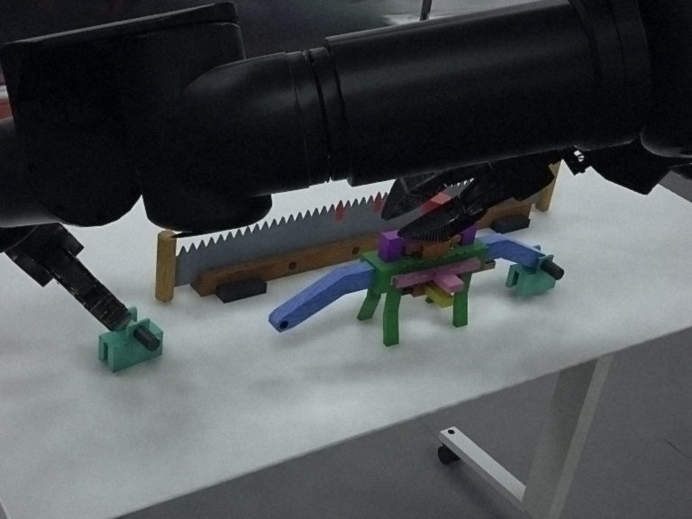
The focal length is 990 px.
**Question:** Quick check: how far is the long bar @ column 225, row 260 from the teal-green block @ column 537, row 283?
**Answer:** ~0.41 metres

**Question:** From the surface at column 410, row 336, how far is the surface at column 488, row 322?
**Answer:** Looks like 0.11 metres.

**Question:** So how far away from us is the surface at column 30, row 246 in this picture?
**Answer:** It's 0.88 metres away.

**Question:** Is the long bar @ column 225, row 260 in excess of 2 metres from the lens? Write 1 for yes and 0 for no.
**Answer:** 0

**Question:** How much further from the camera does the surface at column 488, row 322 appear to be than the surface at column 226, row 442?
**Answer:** I'd say 0.26 metres.

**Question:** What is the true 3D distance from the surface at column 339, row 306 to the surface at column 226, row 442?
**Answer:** It's about 0.29 metres.

